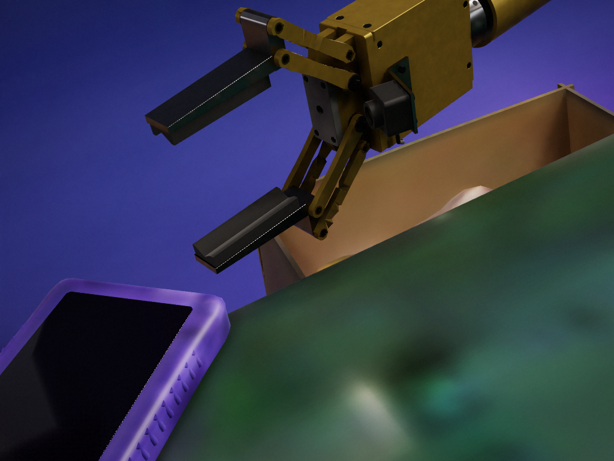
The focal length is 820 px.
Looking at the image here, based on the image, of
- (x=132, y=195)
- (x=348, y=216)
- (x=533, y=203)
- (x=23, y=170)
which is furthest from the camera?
(x=23, y=170)

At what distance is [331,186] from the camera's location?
506 millimetres

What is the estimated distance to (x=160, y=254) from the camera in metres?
1.66

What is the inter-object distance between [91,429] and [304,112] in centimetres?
170.9

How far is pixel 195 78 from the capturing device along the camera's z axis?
2.30 metres

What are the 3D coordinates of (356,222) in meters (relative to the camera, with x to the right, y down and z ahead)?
(0.054, -0.009, 0.884)

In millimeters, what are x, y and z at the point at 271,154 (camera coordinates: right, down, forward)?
(-82, -177, 1903)

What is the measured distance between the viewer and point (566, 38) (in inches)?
84.45

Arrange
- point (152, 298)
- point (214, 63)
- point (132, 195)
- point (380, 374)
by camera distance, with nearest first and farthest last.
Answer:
1. point (380, 374)
2. point (152, 298)
3. point (132, 195)
4. point (214, 63)

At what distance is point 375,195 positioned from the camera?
0.88m

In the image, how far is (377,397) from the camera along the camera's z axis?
1.309 feet

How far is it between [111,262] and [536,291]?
4.350 feet

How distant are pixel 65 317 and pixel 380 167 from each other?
1.570ft

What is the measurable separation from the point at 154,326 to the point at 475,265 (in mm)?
183

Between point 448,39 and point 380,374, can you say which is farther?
point 448,39

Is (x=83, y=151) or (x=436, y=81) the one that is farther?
(x=83, y=151)

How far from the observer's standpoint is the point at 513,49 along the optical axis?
214.2 cm

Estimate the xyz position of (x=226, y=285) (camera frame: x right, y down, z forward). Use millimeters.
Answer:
(-152, 104, 1545)

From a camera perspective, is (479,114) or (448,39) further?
(479,114)

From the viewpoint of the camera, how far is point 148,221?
1.76 m

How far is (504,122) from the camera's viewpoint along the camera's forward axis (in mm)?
894

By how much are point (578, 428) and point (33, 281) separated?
57.03 inches

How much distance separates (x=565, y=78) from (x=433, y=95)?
1569mm
